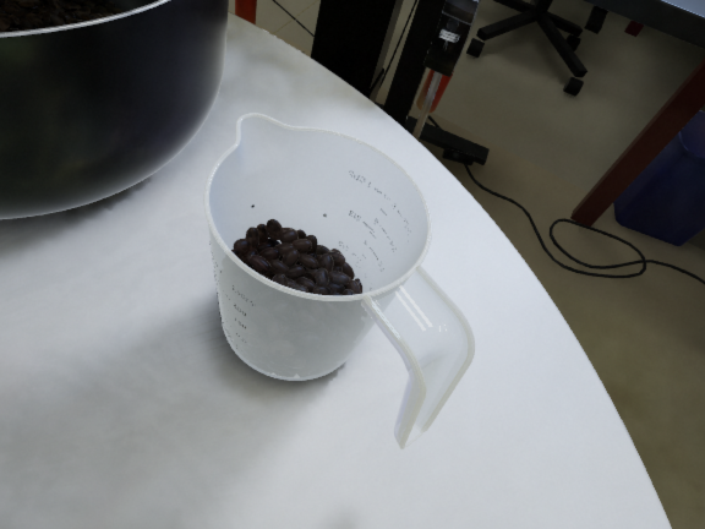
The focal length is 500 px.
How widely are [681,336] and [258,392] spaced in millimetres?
1437

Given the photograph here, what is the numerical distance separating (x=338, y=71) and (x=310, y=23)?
58.51 inches

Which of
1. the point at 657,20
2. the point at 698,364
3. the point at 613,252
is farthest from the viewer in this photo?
the point at 613,252

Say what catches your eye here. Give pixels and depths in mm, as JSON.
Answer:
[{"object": "measuring jug", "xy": [373, 235], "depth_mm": 230}, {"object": "beans", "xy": [291, 265], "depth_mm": 229}]

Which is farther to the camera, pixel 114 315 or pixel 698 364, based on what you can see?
pixel 698 364

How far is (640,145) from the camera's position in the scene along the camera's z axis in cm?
127.7

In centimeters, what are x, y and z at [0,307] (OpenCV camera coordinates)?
(-15.4, 1.9, 21.6)

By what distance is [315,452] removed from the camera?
0.211 meters

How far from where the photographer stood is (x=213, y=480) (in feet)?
0.641

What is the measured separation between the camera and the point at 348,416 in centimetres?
22.3

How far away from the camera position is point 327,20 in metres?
0.484

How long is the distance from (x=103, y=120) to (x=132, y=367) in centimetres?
10.5

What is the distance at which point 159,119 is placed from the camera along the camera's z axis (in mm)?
232

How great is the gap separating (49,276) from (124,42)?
0.112 meters

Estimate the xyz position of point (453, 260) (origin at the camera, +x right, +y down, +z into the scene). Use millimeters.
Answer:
(59, -3, 294)

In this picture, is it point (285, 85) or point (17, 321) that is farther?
point (285, 85)

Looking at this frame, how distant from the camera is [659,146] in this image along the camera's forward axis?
1.259m

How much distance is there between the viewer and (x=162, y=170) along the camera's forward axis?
11.16 inches
